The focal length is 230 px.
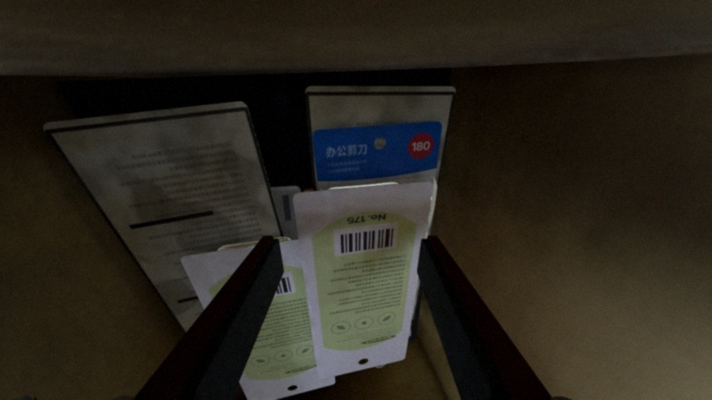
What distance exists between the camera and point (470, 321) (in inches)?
2.56

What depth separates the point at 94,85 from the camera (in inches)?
4.84

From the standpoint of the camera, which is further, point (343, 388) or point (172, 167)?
point (343, 388)

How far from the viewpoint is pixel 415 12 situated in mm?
17

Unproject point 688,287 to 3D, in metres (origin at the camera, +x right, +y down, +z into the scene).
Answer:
(0.103, 0.027, 0.071)

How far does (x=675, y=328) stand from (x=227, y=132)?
0.20 m

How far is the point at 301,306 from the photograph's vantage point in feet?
0.59

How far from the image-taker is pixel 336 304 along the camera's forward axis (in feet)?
0.55

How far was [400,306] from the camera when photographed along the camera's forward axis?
185 millimetres

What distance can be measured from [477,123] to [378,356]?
21.0cm

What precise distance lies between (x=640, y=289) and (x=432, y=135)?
112 mm

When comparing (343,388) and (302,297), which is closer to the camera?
(302,297)

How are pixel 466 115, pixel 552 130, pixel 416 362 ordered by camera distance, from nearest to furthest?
pixel 552 130 < pixel 466 115 < pixel 416 362

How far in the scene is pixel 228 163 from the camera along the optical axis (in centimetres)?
13.2

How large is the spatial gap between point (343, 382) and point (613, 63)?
0.33 meters

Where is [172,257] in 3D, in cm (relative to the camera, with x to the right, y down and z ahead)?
(-11.9, 3.8, 14.9)

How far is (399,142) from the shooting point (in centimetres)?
14.6
